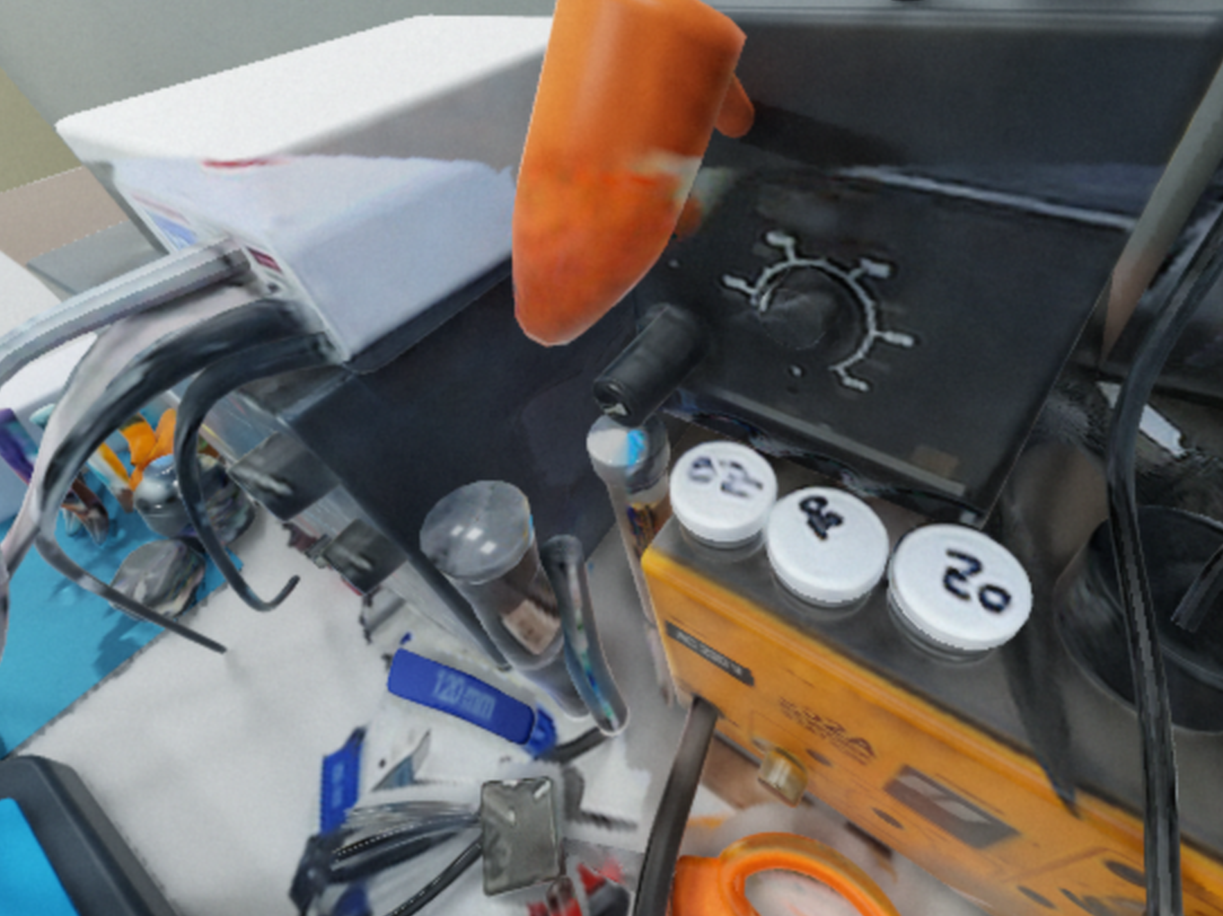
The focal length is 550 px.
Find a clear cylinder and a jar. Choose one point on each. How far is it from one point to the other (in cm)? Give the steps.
Clear cylinder: at (493, 538), depth ≈ 14.0 cm
Jar: at (808, 526), depth ≈ 13.9 cm
Difference in the image plane ≈ 8.0 cm
Depth difference = 14.0 − 13.9 = 0.1 cm
Distance = √(difference in the image plane² + depth difference²) = √(8.0² + 0.1²) = 8.0 cm
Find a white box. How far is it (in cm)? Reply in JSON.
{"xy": [409, 147], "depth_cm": 13.9}
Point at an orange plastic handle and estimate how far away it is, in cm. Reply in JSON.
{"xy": [592, 118], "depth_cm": 4.9}
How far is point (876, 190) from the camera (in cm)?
10.9
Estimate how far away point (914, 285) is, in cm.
11.8
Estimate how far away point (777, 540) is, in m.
0.137
